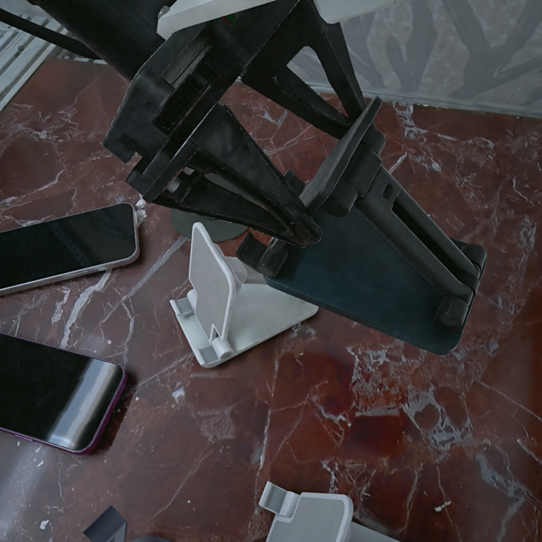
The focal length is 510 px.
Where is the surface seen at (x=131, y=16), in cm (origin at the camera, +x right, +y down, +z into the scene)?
(-5.3, -9.8, 19.4)

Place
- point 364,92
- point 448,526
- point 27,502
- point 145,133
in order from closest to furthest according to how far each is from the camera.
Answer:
point 145,133, point 448,526, point 27,502, point 364,92

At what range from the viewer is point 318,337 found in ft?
1.336

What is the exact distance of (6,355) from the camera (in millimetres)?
411

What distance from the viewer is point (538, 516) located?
0.326m

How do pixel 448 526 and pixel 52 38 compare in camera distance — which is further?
pixel 448 526

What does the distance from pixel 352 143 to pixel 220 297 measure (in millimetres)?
165

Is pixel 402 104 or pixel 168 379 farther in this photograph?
pixel 402 104

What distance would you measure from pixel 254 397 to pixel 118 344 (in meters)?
0.124

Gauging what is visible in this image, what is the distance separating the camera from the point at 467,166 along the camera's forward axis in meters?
0.492

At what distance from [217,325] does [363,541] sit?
0.172m

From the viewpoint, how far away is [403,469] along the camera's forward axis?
348mm

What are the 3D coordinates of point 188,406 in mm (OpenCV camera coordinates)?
(-63, 103, 385)

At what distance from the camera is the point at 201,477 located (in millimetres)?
357

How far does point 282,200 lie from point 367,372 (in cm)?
21.8

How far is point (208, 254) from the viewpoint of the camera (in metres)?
0.348

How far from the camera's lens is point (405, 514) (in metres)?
0.333
